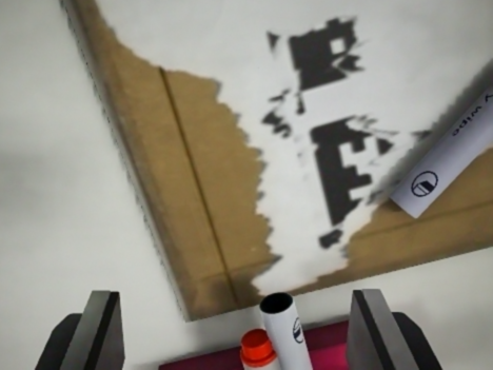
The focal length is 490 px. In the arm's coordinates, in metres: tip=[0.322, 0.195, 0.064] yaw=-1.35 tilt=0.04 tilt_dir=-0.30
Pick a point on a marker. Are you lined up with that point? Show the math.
Marker: pixel (296, 354)
Where the gripper would land: (225, 175)
Error right in the picture ≈ 0.034 m
Error up in the picture ≈ -0.080 m
Picture right, in the arm's axes = (cos(yaw), sin(yaw)) = (cos(-1.35), sin(-1.35)) = (0.219, -0.976)
Picture up, in the arm's axes = (-sin(yaw), cos(yaw)) = (0.976, 0.219)
Move = error right × picture right + error up × picture up = 0.034 × (0.219, -0.976) + (-0.080) × (0.976, 0.219) = (-0.071, -0.051) m
Target = tip + move = (0.322, 0.195) + (-0.071, -0.051) = (0.251, 0.144) m
Distance to move = √((-0.071)² + (-0.051)²) = 0.087 m
Lined up (within 0.02 m)? 0.087 ≥ 0.02, so no
